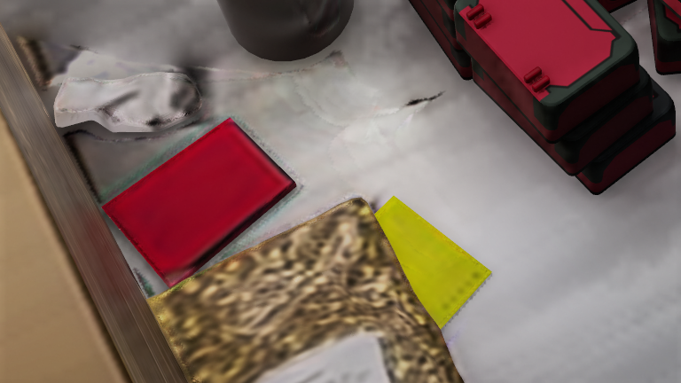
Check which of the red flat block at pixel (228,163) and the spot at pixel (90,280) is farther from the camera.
The red flat block at pixel (228,163).

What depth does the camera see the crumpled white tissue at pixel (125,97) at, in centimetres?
113.4cm.

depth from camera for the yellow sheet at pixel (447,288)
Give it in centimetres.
105.6cm.

